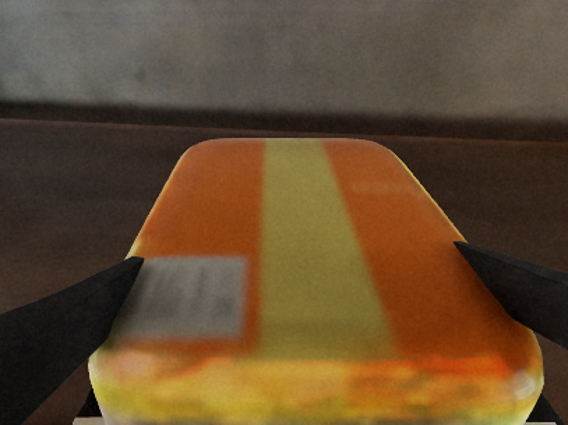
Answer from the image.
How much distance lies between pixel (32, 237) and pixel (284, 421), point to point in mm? Looks like 183 millimetres.
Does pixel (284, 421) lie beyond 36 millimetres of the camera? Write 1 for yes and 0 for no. 1
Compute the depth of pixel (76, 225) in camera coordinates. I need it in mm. Around 198 millimetres.
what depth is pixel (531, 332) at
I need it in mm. Maybe 71 millimetres.
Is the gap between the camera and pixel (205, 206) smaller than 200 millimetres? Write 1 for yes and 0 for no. 1
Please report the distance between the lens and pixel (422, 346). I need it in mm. Close to 64 millimetres.
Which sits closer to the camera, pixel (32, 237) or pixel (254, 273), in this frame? Pixel (254, 273), I think.
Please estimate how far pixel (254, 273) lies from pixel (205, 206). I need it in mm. Just about 31 millimetres.
